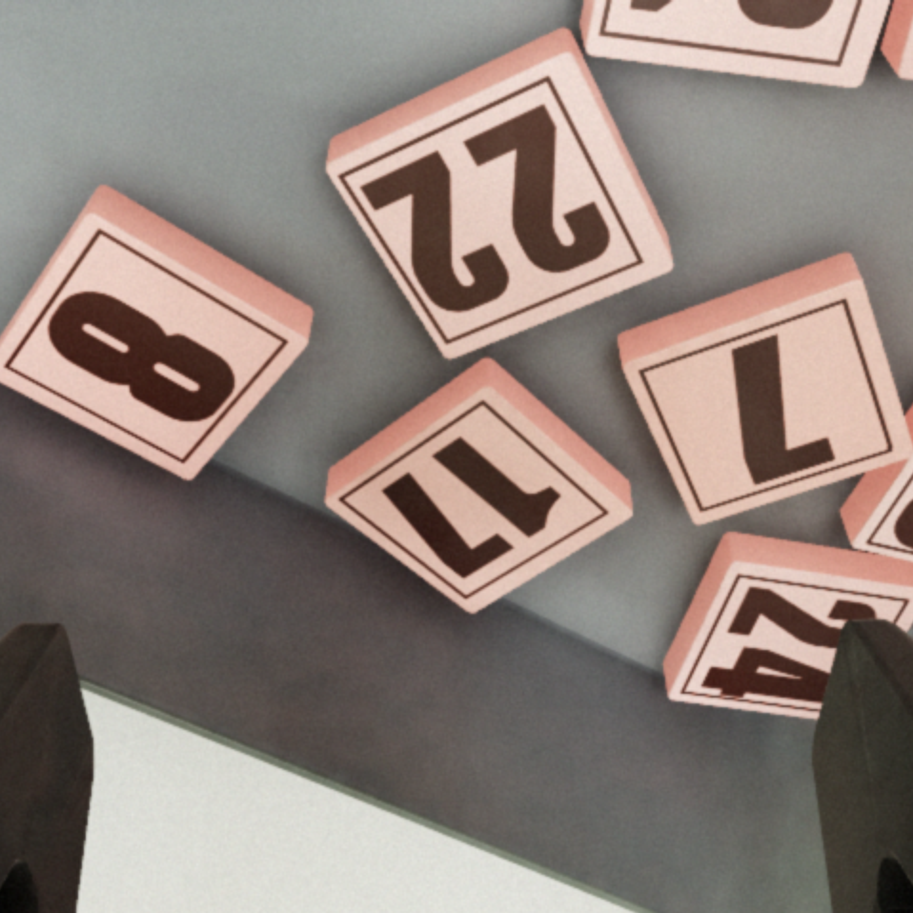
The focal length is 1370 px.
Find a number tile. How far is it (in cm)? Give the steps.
Position in the image: (81, 349)
Endpoints: (40, 276), (255, 404)
Size in pixels = √((255 - 40)² + (404 - 276)²) = 250 px
Real size ≈ 3.0 cm
Distance from the camera = focal length × real size / size in pixels = 1370 × 3.0 / 250 = 16.4 cm
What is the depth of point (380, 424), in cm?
18.4
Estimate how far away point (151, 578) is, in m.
0.175
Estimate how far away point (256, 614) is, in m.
0.181
